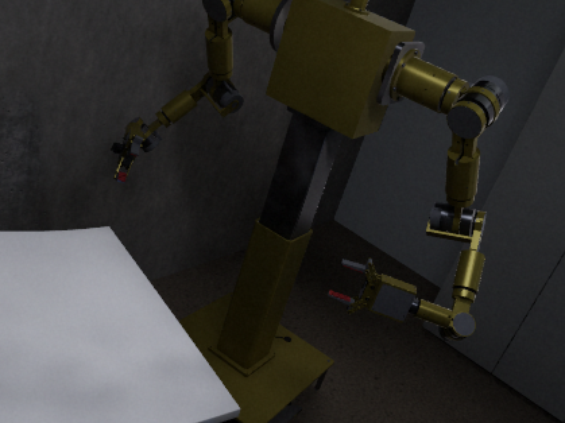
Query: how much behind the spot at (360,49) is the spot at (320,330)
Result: The spot at (320,330) is farther by 1.32 m.
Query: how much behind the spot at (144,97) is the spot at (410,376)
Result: The spot at (410,376) is farther by 0.49 m.
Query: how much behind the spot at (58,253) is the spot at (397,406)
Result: The spot at (397,406) is farther by 1.21 m.
